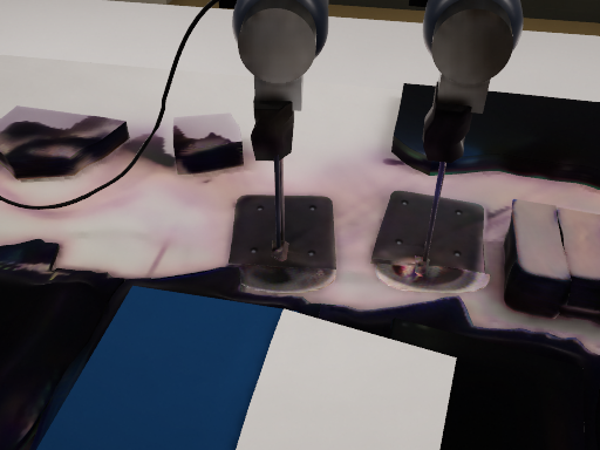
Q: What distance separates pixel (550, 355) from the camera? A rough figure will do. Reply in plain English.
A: It's 31 in away.
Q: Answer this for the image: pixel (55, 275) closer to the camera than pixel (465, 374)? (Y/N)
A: N
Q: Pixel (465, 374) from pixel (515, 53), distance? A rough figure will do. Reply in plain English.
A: They're about 45 in apart.
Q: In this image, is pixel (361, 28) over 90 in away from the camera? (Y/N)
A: N
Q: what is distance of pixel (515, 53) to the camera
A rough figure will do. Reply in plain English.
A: The depth is 64 in.
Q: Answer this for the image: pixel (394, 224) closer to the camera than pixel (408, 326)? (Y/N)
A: N
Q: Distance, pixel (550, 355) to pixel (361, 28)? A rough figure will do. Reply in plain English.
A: Estimated: 49 in.
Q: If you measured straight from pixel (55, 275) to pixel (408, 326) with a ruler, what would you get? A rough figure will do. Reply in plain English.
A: 22 in
